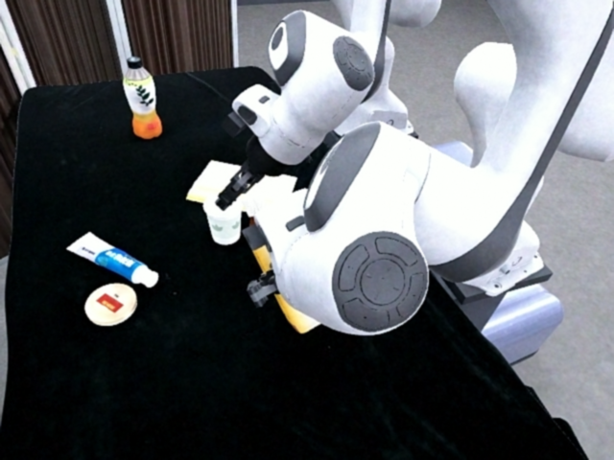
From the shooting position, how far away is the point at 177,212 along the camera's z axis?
2.899ft

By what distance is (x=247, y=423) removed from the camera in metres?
0.589

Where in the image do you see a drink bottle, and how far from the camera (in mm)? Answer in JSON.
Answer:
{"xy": [144, 87], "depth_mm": 975}

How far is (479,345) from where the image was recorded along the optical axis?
0.709m

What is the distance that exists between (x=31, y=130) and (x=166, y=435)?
2.837 feet

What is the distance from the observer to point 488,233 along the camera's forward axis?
0.347 m

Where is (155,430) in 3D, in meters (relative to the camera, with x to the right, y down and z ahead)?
(-0.203, 0.270, 0.572)

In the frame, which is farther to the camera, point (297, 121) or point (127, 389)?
point (127, 389)

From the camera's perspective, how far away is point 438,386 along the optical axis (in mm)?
651

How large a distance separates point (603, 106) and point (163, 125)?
960 mm

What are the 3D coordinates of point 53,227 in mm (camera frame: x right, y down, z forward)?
(-491, -5, 825)

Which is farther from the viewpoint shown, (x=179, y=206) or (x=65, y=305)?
(x=179, y=206)

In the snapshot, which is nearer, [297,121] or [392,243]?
[392,243]

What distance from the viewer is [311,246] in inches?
13.26

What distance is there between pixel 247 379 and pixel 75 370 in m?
0.250

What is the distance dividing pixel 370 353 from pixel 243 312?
8.67 inches

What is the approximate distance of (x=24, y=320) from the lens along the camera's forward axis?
67.5 centimetres

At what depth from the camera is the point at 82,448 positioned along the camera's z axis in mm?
550
